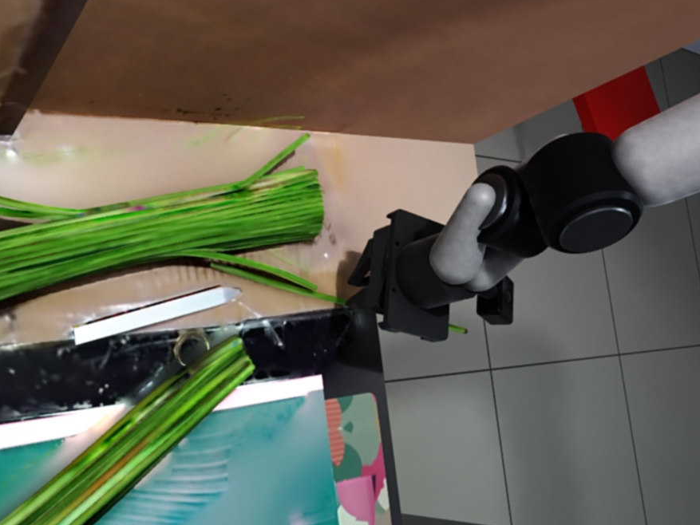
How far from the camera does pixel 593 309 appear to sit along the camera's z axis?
2.185 m

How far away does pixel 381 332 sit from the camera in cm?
166.1

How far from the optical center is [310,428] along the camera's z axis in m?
0.636

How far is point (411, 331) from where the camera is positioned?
22.26 inches

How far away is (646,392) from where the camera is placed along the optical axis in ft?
7.447

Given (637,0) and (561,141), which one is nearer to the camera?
(561,141)

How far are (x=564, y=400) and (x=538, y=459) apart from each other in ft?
0.686

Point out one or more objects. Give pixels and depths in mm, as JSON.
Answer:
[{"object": "long green rod", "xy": [340, 300], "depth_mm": 674}, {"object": "flat white strip", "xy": [168, 311], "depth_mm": 571}, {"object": "patterned cloth", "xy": [355, 498], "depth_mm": 650}]

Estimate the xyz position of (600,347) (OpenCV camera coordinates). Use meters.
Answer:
(0.776, 0.264, 2.169)

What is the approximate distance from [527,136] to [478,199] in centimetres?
175.8

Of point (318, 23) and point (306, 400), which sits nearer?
point (318, 23)

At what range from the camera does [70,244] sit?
490mm

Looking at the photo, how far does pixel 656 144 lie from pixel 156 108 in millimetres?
381

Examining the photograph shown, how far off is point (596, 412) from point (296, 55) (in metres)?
1.853

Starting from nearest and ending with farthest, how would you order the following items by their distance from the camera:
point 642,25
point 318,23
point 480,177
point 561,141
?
point 561,141, point 318,23, point 480,177, point 642,25

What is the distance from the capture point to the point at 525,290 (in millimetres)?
2008

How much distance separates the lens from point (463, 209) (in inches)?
19.59

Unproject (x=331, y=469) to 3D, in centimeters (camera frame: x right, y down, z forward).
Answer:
(-1.7, 19.1, 64.0)
